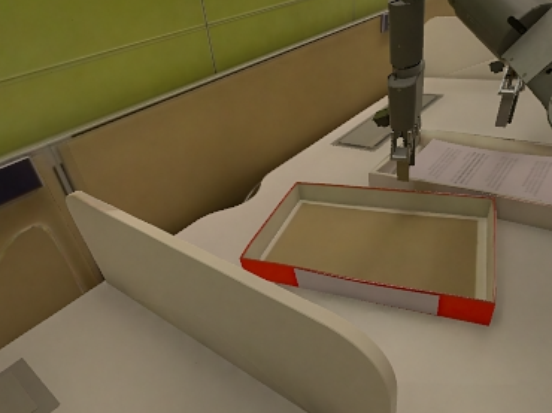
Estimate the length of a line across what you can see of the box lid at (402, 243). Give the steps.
Real size ≈ 39.7 cm
Edge pixels: (268, 217), (496, 262)
Size in the image = sqrt((496 - 268)^2 + (262 - 217)^2) = 232 px
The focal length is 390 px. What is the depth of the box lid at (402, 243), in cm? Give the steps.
Depth = focal length * real size / size in the image = 390 * 39.7 / 232 = 66.7 cm
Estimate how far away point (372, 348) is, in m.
0.329
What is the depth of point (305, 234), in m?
0.762
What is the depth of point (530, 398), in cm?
44.1
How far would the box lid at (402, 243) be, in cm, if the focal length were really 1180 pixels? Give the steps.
Depth = focal length * real size / size in the image = 1180 * 39.7 / 232 = 201.9 cm
